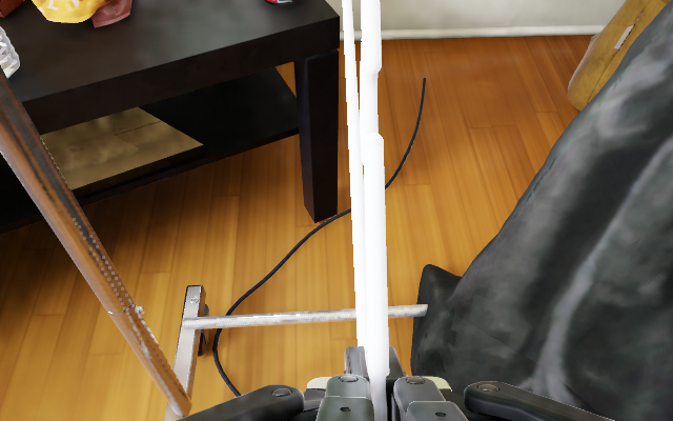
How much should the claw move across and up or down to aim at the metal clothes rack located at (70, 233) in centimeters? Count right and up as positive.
[-20.5, +3.9]

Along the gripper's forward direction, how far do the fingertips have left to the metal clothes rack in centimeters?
18.8

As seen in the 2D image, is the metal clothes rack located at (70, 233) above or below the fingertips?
above

